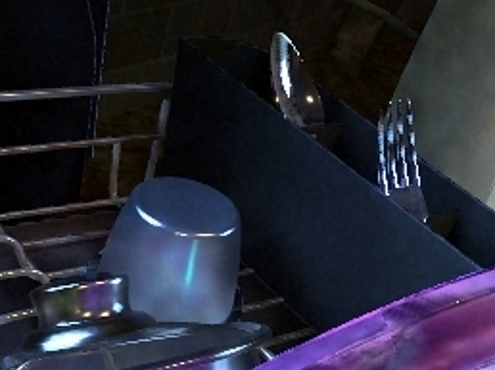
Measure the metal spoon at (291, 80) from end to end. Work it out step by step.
Physical size ≈ 5.5 cm
Edge pixels: (275, 32), (306, 126)
Apparent size = √((306 - 275)² + (126 - 32)²) = 99 px
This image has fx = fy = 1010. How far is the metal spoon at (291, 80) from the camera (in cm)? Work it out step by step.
Depth = focal length × physical size / apparent size = 1010 × 5.5 / 99 = 56.1 cm
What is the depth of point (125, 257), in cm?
52.7
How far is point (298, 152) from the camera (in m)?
0.549
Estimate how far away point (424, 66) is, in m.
0.731
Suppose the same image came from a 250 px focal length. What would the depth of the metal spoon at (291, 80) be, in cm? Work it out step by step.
Depth = focal length × physical size / apparent size = 250 × 5.5 / 99 = 13.9 cm
